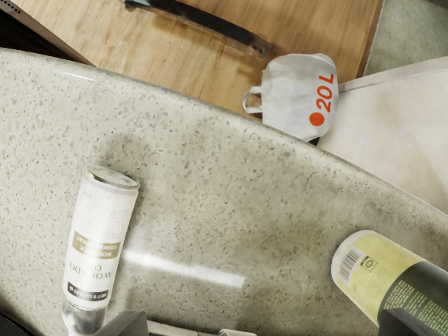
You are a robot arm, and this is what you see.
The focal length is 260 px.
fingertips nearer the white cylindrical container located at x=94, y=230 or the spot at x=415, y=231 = the white cylindrical container located at x=94, y=230
